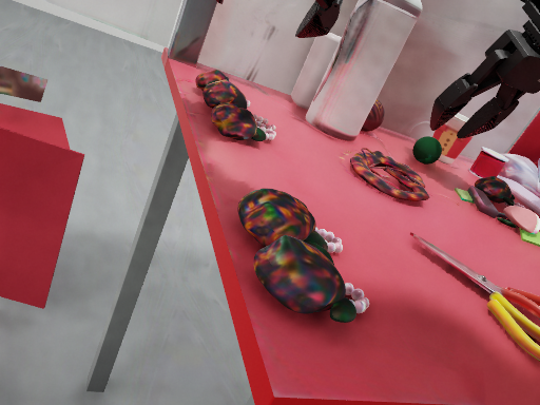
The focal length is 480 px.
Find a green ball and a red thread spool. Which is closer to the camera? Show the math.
Green ball: at (425, 148), depth ≈ 75.2 cm
Red thread spool: at (489, 168), depth ≈ 84.2 cm
Comparison: 75.2 < 84.2
Closer to the camera: green ball
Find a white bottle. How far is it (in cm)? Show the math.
Location: (353, 68)
Endpoints: (336, 48), (388, 74)
Size in the image = sqrt((388 - 336)^2 + (74 - 48)^2) = 58 px
Real size ≈ 8.0 cm
Depth = focal length * real size / size in the image = 480 * 8.0 / 58 = 66.2 cm
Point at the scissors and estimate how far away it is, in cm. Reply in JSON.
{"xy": [514, 316], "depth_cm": 38.0}
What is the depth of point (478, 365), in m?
0.310
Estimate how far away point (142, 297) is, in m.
1.311
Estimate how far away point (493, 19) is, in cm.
82.1
